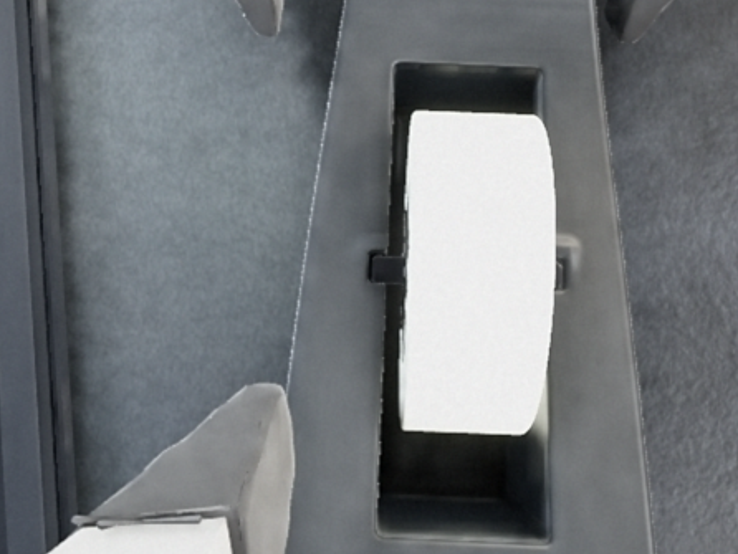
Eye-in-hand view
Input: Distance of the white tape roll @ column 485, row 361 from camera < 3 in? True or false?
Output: False
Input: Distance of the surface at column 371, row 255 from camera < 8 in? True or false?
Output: True
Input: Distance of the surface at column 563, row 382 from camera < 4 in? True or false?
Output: False
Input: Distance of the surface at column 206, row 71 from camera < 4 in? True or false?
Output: False
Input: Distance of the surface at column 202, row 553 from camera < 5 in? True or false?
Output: True
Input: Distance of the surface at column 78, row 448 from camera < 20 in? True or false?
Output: True
